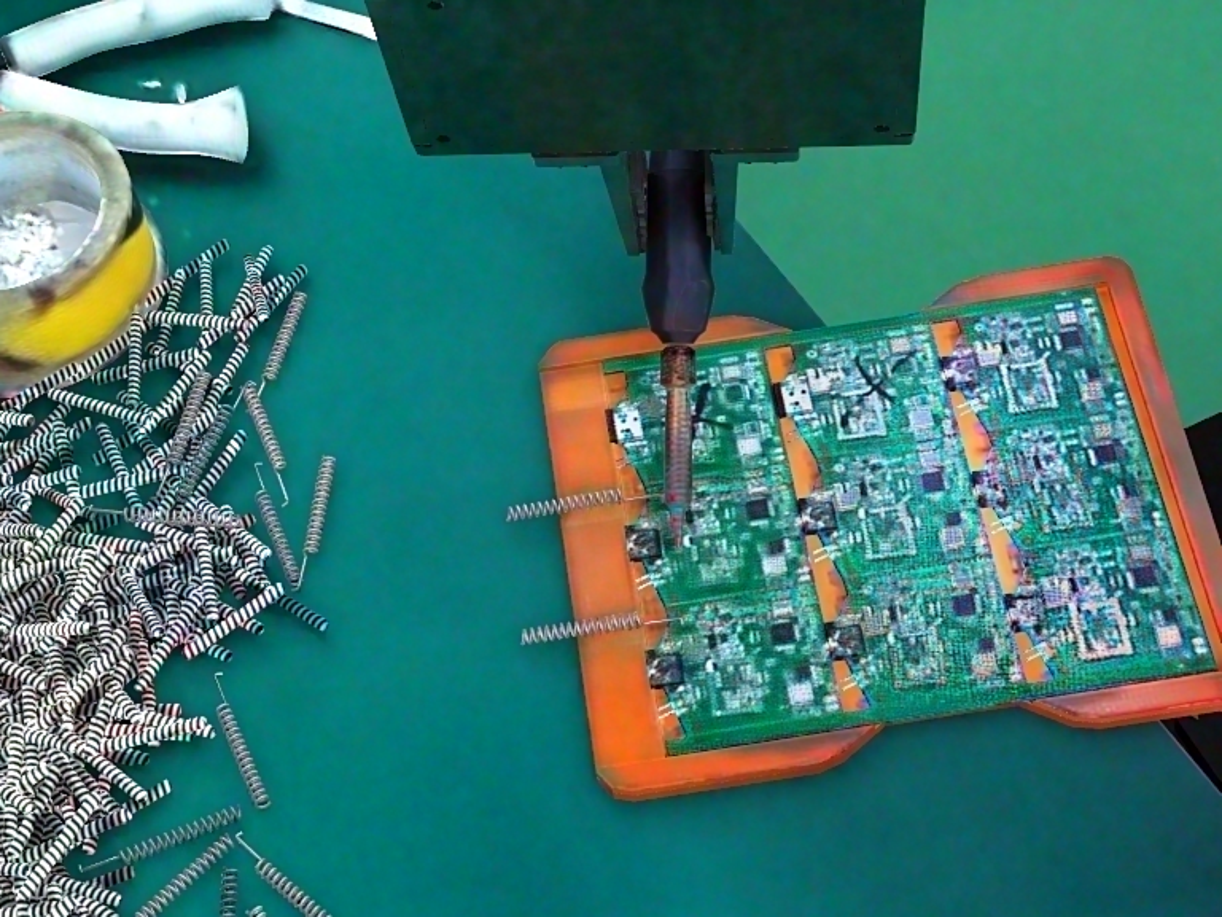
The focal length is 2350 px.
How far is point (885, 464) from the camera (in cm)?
81.4
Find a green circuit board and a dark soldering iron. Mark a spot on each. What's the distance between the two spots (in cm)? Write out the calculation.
Green circuit board: at (1141, 608), depth: about 77.6 cm
Dark soldering iron: at (688, 287), depth: about 77.1 cm
Offset in the image plane: about 18.4 cm
Depth offset = 77.6 - 77.1 = 0.5 cm
Straight-line distance = sqrt(offset in the image plane^2 + depth offset^2) = sqrt(18.4^2 + 0.5^2) = 18.4 cm
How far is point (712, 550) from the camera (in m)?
0.800
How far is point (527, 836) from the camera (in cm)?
75.4
